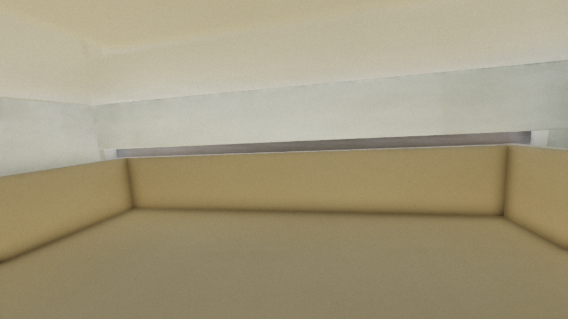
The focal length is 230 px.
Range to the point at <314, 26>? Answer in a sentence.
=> Looking through the camera, the point at <314, 26> is about 10.5 centimetres away.
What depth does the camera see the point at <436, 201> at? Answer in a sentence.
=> The distance between the lens and the point at <436, 201> is 24.0 centimetres.
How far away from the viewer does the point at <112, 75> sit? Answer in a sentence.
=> The camera depth at the point at <112, 75> is 16.6 centimetres.
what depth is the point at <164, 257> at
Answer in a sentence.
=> The distance from the camera to the point at <164, 257> comes out to 18.7 centimetres.
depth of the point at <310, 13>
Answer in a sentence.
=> The depth of the point at <310, 13> is 9.3 centimetres.
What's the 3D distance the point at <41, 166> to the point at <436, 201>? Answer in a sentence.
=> A straight line from the point at <41, 166> to the point at <436, 201> would be 42.7 centimetres long.
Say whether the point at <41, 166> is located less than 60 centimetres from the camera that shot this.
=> Yes
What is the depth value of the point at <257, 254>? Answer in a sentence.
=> The point at <257, 254> has a depth from the camera of 18.4 centimetres.
